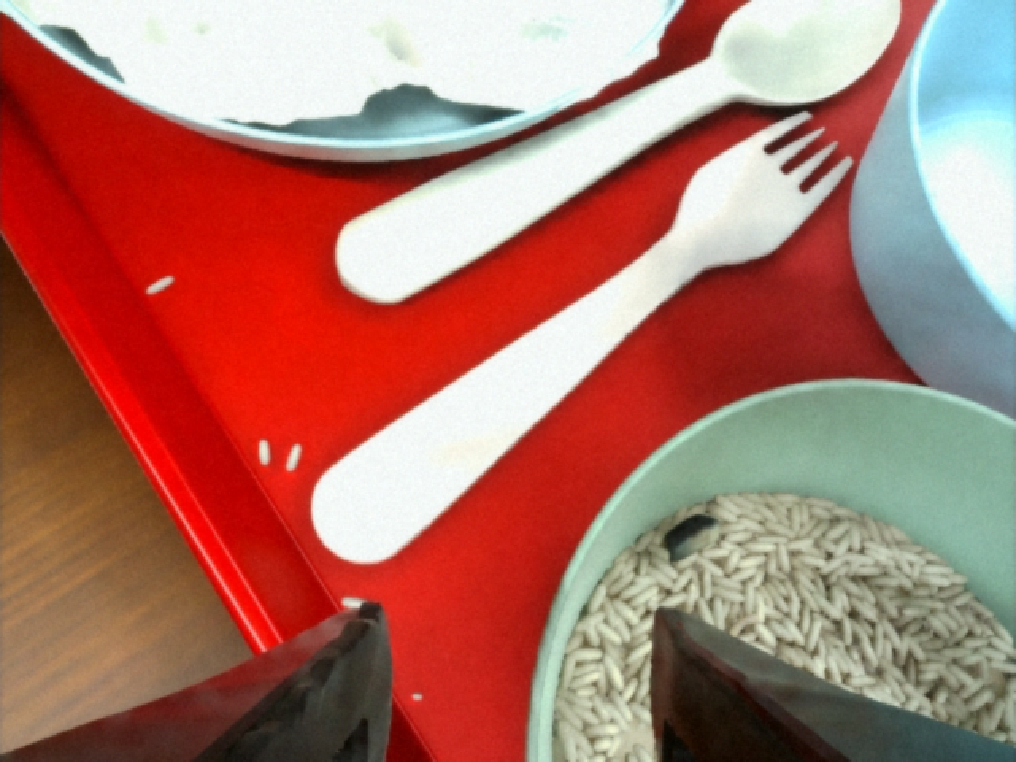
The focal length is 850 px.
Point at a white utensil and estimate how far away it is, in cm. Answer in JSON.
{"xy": [738, 186], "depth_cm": 19.8}
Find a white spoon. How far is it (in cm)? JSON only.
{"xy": [488, 213], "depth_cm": 19.0}
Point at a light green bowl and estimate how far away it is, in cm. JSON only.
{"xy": [835, 426], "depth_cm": 15.6}
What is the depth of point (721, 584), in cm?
16.8
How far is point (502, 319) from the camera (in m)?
0.191
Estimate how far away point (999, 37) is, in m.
0.207
